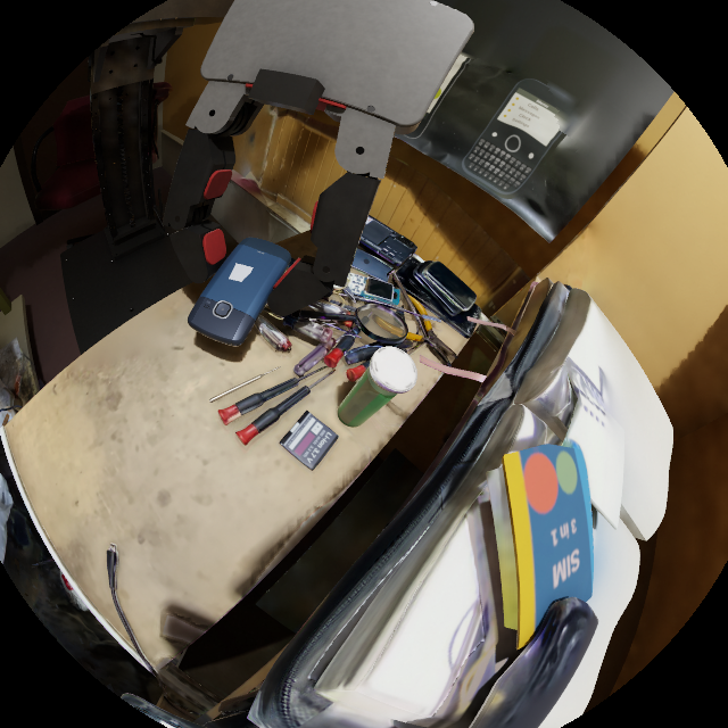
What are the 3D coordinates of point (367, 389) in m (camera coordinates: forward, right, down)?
(0.209, 0.003, 0.019)

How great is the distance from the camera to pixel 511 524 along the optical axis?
7.0cm

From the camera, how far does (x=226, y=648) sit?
22.9cm

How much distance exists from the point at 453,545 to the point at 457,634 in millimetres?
35

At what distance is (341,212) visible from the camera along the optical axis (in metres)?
0.183

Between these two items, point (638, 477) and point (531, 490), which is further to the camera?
point (638, 477)

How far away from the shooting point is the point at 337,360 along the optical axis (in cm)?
29.2

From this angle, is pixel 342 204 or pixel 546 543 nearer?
pixel 546 543

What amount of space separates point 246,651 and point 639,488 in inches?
21.60

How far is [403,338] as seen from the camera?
1.056 feet

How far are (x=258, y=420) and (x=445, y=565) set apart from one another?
0.650 feet

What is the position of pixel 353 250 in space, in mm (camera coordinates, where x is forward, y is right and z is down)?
(202, -8, -85)

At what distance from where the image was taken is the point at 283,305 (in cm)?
23.6

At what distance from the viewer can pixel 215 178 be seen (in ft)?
0.566

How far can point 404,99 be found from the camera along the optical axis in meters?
0.127

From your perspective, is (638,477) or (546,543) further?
(638,477)

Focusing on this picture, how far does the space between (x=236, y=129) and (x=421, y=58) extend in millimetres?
150
